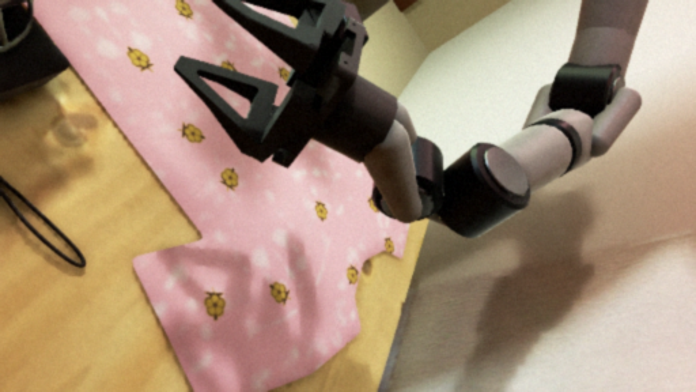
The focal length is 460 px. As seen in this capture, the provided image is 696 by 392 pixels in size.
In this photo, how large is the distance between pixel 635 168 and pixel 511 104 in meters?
0.65

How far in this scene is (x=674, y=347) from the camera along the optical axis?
472 millimetres

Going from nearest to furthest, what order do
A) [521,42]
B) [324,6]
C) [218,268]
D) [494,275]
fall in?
[324,6]
[218,268]
[494,275]
[521,42]

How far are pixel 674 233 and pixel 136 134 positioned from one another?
645 millimetres

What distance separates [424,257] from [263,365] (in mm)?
591

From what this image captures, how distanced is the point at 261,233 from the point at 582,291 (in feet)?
1.43

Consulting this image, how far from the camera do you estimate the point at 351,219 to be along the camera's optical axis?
22.58 inches

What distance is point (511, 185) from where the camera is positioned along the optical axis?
0.35 m

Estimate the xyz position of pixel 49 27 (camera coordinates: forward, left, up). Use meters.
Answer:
(0.369, 0.241, 0.135)

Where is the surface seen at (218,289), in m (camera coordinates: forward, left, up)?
(0.394, 0.112, -0.080)

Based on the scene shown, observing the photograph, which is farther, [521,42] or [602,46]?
[521,42]

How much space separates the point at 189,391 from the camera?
1.146 ft

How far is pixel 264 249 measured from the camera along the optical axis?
44.9cm

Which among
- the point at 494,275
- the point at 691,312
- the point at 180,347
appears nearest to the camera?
the point at 180,347

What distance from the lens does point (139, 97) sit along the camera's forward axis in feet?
1.33

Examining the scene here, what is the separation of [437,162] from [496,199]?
0.06m

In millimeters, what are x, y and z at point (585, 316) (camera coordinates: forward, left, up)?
(574, -298, -151)

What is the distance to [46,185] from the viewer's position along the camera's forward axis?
32.8 cm

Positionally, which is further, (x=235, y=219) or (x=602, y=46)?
(x=602, y=46)

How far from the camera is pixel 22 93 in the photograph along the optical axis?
336 millimetres

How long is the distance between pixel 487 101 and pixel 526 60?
257 millimetres

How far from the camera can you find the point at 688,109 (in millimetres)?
791

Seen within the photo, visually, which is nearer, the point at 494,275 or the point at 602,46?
the point at 602,46
